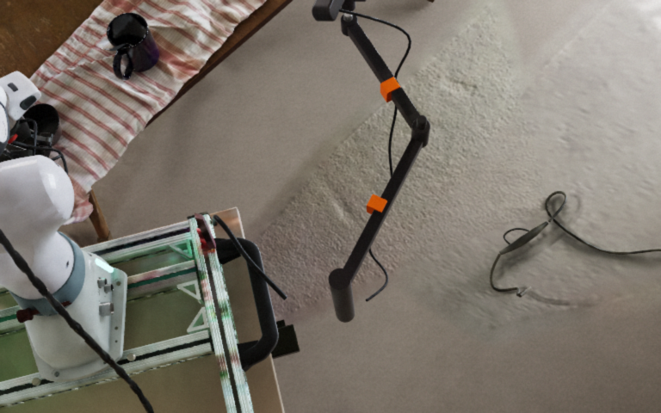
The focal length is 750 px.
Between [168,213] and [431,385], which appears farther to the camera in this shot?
[168,213]

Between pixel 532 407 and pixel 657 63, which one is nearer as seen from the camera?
pixel 532 407

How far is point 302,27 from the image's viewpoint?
2.556 meters

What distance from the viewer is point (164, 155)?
2.403 metres

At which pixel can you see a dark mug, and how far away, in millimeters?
(124, 27), 1533 millimeters

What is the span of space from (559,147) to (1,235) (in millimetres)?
1839

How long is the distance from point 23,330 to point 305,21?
1.570 metres

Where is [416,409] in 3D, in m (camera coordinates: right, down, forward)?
(0.234, 0.553, 2.051)

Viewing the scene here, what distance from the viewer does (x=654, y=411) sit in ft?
6.587

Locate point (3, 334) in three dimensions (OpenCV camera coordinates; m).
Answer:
(-0.572, 0.224, 1.315)

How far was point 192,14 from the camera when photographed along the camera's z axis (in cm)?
158.5

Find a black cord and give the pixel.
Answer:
(231, 234)

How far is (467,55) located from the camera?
8.103 feet

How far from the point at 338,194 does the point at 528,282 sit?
622 millimetres

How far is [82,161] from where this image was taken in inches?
58.67

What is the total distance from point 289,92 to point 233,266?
1.212m

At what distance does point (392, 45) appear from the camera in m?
2.504

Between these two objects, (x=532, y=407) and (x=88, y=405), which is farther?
(x=532, y=407)

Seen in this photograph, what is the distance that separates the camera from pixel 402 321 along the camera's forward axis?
7.042 ft
